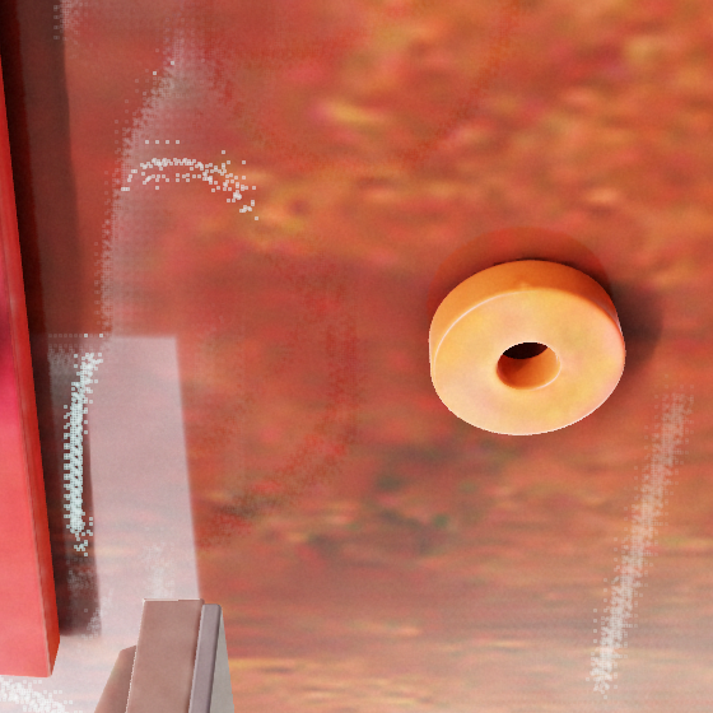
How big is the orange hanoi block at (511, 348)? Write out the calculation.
Real size ≈ 3.0 cm
Opposite edges: (430, 356), (623, 338)
Apparent size = sqrt((623 - 430)^2 + (356 - 338)^2) = 194 px
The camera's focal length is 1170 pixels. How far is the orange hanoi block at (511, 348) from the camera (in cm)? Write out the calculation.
Depth = focal length * real size / apparent size = 1170 * 3.0 / 194 = 18.1 cm
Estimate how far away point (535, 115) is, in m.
0.164
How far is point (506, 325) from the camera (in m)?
0.177
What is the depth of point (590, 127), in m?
0.165
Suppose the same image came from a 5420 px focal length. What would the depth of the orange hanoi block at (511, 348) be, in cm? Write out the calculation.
Depth = focal length * real size / apparent size = 5420 * 3.0 / 194 = 83.8 cm
